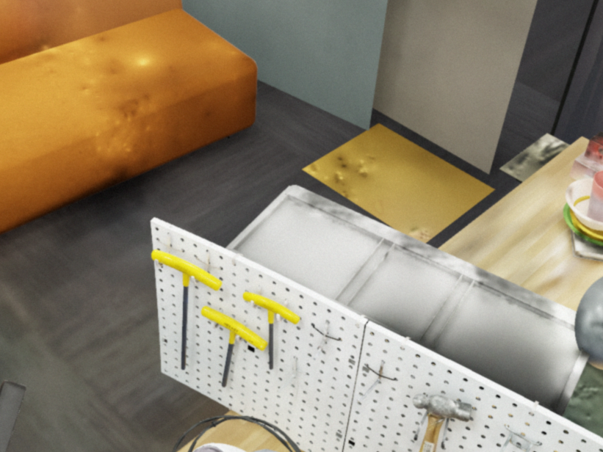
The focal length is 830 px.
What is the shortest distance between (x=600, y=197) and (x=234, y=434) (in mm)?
1027

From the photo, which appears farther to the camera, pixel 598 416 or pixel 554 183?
pixel 554 183

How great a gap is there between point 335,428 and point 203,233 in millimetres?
1674

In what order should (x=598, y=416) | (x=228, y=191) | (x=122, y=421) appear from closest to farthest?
(x=598, y=416)
(x=122, y=421)
(x=228, y=191)

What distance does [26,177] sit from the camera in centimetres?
272.9

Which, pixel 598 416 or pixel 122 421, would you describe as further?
pixel 122 421

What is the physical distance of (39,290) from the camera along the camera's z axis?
2773mm

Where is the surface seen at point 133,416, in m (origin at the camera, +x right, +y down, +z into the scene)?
(-0.493, 0.559, 2.436)

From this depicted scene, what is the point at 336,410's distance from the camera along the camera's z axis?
1.410 m

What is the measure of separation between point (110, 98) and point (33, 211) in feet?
1.555

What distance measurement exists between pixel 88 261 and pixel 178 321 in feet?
4.818

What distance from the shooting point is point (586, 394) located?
1.580 m

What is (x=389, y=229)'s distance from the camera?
4.634 ft

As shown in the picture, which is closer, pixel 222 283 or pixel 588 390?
pixel 222 283

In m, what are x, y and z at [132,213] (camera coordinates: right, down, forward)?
(-0.630, -0.048, 3.086)

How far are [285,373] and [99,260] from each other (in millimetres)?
1619

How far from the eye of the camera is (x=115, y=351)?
2606mm

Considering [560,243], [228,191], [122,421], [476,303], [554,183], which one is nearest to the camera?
[476,303]

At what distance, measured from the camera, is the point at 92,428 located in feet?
7.870

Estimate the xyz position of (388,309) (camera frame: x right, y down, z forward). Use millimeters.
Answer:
(137, 131, 1294)

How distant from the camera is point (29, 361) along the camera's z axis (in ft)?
8.394

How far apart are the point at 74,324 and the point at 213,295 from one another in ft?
4.611

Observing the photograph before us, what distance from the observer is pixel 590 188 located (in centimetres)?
205.8
